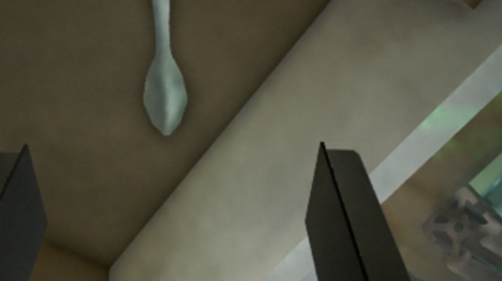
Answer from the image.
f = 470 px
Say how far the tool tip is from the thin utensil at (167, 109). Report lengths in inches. 6.9 in
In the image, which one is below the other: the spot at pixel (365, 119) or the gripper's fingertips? The gripper's fingertips
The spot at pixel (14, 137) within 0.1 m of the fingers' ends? No
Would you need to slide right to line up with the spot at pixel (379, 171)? Yes
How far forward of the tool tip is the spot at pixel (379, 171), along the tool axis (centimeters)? 5.1 cm
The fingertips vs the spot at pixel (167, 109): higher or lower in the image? Lower
